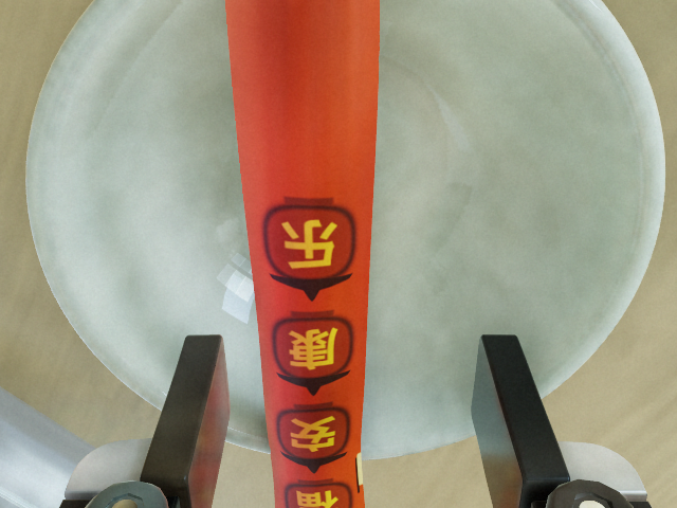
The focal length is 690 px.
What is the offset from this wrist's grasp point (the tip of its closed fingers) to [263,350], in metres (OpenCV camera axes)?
(-0.019, -0.001, 0.013)

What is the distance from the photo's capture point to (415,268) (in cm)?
19.7

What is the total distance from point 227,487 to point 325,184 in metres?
0.18

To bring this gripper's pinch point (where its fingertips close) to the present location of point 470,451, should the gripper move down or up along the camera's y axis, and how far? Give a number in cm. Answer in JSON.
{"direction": "down", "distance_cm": 5.3}

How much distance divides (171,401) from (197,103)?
0.08 m

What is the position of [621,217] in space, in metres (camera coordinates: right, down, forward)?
(0.061, -0.008, 0.147)

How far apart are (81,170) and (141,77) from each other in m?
0.02

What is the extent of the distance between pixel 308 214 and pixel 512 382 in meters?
0.05

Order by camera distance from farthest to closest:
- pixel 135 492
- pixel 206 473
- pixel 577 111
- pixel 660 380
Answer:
pixel 660 380, pixel 577 111, pixel 206 473, pixel 135 492

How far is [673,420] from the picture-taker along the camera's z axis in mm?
257

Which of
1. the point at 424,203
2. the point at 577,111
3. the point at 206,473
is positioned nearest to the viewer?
the point at 206,473

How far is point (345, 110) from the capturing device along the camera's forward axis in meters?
0.12

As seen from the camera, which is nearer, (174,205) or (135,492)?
(135,492)

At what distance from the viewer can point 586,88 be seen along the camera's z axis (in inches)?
5.50

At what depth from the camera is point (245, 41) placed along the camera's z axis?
4.69 inches

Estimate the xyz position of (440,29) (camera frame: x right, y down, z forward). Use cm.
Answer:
(2.4, -5.3, 16.0)

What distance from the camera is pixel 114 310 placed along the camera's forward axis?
161 millimetres

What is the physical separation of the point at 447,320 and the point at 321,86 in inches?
3.56

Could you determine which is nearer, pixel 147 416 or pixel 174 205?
pixel 174 205

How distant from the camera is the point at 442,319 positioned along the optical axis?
19.0 centimetres

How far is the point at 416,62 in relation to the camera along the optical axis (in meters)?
0.17

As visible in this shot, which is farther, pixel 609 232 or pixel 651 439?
pixel 651 439

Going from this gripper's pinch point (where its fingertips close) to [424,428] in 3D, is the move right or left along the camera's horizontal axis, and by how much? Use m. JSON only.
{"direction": "right", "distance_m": 0.019}

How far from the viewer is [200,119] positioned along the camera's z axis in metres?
0.17

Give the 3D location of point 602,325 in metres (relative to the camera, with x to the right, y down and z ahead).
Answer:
(0.060, 0.016, 0.155)

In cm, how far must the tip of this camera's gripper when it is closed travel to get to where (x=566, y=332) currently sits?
5.6

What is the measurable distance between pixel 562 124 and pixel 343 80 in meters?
0.06
